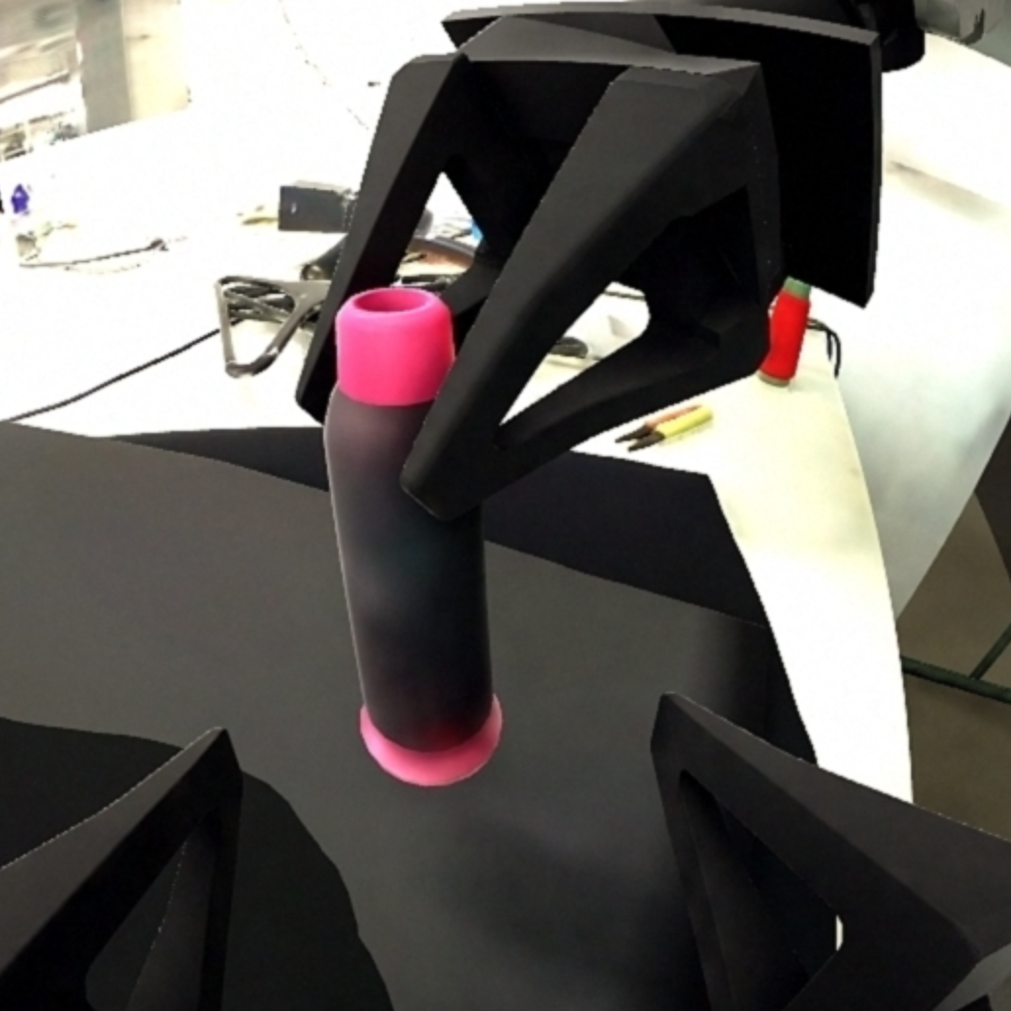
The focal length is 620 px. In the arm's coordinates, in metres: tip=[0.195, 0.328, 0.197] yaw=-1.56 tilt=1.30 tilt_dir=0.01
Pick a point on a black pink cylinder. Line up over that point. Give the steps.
Black pink cylinder: at (404, 561)
Spot straight below the gripper: (449, 909)
Error right in the picture ≈ -0.006 m
Error up in the picture ≈ 0.026 m
Picture right, in the arm's axes = (cos(yaw), sin(yaw)) = (cos(-1.56), sin(-1.56)) = (0.011, -1.000)
Picture up, in the arm's axes = (-sin(yaw), cos(yaw)) = (1.000, 0.011)
Move = error right × picture right + error up × picture up = -0.006 × (0.011, -1.000) + 0.026 × (1.000, 0.011) = (0.026, 0.006) m
Goal = tip + move = (0.195, 0.328) + (0.026, 0.006) = (0.221, 0.334) m
Length of the move = √(0.026² + 0.006²) = 0.027 m
Already lined up (within 0.02 m)? 0.027 ≥ 0.02, so no
